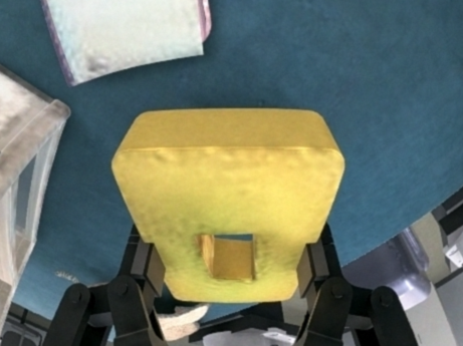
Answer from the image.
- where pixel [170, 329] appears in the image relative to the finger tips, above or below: below
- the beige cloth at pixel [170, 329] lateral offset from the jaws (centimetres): 10.6 to the left
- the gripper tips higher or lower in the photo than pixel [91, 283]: higher
